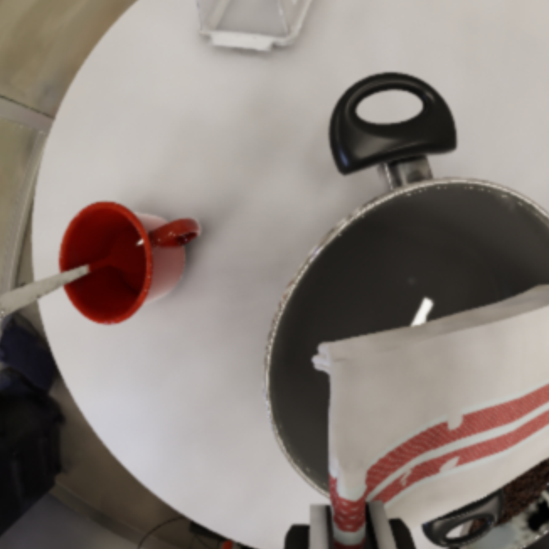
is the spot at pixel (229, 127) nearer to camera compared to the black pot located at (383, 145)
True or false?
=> False.
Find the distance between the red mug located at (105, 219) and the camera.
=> 0.242 meters.
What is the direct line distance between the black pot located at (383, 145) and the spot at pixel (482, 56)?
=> 0.245 meters.
